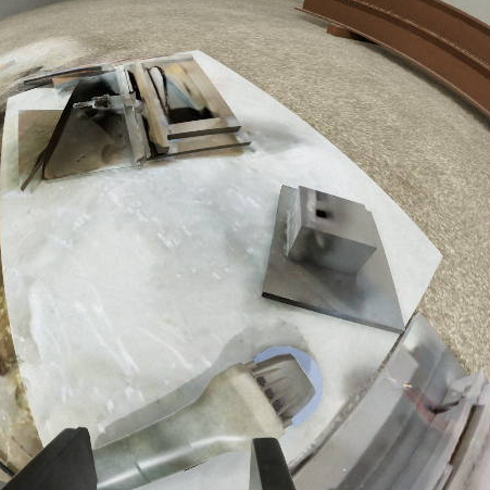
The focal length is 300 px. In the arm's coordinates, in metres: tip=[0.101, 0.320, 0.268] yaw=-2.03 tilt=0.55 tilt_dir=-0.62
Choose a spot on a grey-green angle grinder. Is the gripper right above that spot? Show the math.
Grey-green angle grinder: pixel (286, 391)
Going straight down, the gripper lands at: (181, 448)
Offset right in the picture: about 0.091 m
Offset up in the picture: about 0.051 m
Picture right, in the arm's axes = (cos(yaw), sin(yaw)) = (cos(-2.03), sin(-2.03)) = (-0.443, -0.896)
Picture up, in the arm's axes = (-sin(yaw), cos(yaw)) = (0.896, -0.443)
Move = offset right * picture right + offset up * picture up = 0.091 * (-0.443, -0.896) + 0.051 * (0.896, -0.443) = (0.005, -0.104) m
Target = tip + move = (0.101, 0.320) + (0.005, -0.104) = (0.106, 0.216) m
Distance to move = sqrt(0.005^2 + (-0.104)^2) = 0.104 m
Lined up (within 0.02 m)? 0.104 >= 0.02, so no
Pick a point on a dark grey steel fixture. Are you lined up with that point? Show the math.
Dark grey steel fixture: pixel (328, 275)
Going straight down, the gripper lands at: (181, 448)
Offset right in the picture: about 0.192 m
Offset up in the picture: about 0.216 m
Picture right, in the arm's axes = (cos(yaw), sin(yaw)) = (cos(-2.03), sin(-2.03)) = (-0.443, -0.896)
Picture up, in the arm's axes = (-sin(yaw), cos(yaw)) = (0.896, -0.443)
Move = offset right * picture right + offset up * picture up = 0.192 * (-0.443, -0.896) + 0.216 * (0.896, -0.443) = (0.108, -0.268) m
Target = tip + move = (0.101, 0.320) + (0.108, -0.268) = (0.209, 0.052) m
Distance to move = sqrt(0.108^2 + (-0.268)^2) = 0.289 m
Lined up (within 0.02 m)? 0.289 >= 0.02, so no
